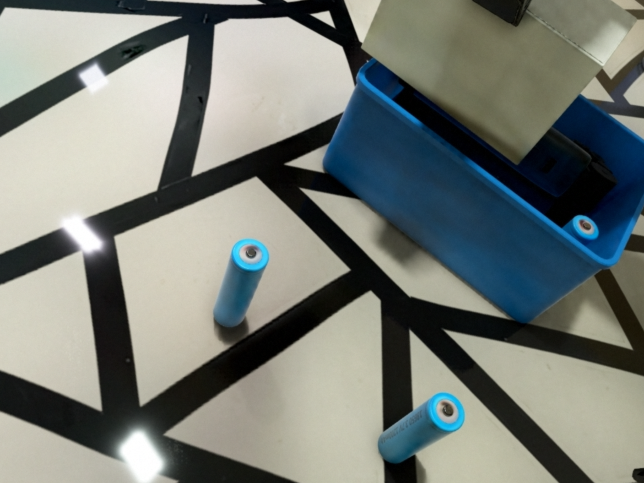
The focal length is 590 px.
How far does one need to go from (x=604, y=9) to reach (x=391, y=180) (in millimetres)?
152

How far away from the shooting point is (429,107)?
432 mm

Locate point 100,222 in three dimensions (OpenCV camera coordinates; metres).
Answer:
(-0.129, -0.011, 0.350)

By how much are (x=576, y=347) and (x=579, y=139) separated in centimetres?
14.9

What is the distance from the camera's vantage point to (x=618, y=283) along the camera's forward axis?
44.6 cm

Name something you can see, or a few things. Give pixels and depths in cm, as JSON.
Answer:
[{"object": "blue battery", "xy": [254, 254], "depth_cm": 28.7}]

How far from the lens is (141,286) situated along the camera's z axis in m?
0.336

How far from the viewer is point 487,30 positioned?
29.1cm

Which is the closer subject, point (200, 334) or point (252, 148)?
point (200, 334)

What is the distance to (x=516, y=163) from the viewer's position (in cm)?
32.7

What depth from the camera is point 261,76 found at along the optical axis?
45.3 cm

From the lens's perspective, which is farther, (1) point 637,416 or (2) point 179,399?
(1) point 637,416

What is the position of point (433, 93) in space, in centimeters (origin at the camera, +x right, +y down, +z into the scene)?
(6.2, -8.2, 33.1)

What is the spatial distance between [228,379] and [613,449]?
0.799 feet

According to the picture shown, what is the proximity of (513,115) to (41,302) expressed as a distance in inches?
10.50

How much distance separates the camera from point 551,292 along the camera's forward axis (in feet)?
1.191

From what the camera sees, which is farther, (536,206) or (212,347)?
(536,206)

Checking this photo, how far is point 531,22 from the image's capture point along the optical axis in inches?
10.88
